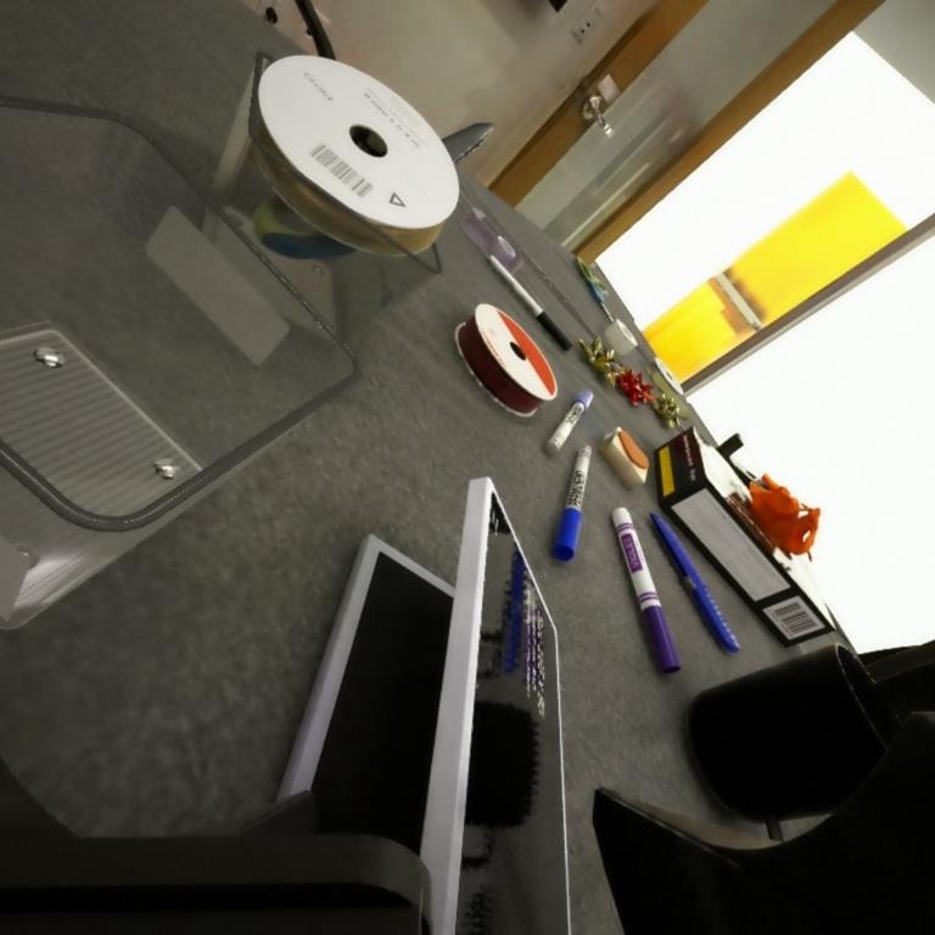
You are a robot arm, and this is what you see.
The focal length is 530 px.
How big is the gap between the gripper tips and the blue utility knife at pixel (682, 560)?
=> approx. 409 mm
How far must the fingertips go to be at the block?
=> approx. 416 mm
how far ahead of the gripper tips is the black cup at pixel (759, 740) along its axis
=> approx. 132 mm
Please estimate how far the spot at pixel (138, 757) lies ahead of the gripper tips along its pointing axis.
=> approx. 5 mm
how far ahead of the gripper tips is the spot at pixel (160, 538) along its axis
=> approx. 56 mm
how far the spot at pixel (336, 800) from gripper fingers
=> approx. 44 mm
Give the two-axis move, ignoring depth, that centers the gripper on the spot at pixel (160, 538).
=> left: 98 mm, up: 51 mm
How far do I shift left or right to line up with the black cup?
=> right: 174 mm
